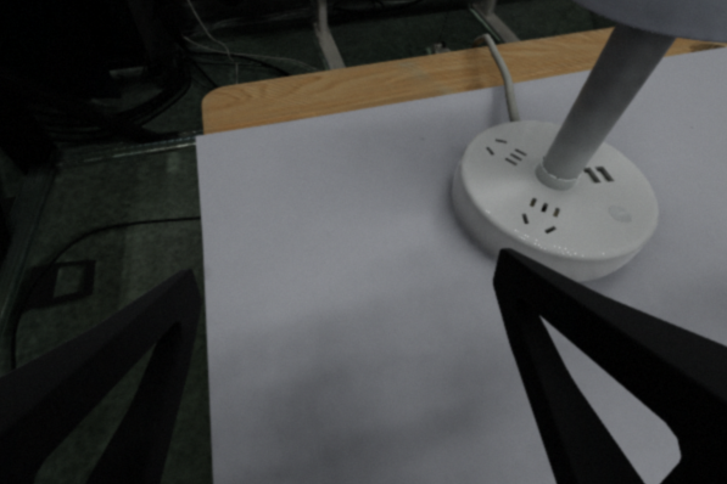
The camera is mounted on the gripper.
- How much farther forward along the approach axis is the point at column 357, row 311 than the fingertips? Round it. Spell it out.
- six centimetres
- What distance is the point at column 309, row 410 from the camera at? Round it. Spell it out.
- eighteen centimetres
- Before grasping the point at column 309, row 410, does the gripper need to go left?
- yes
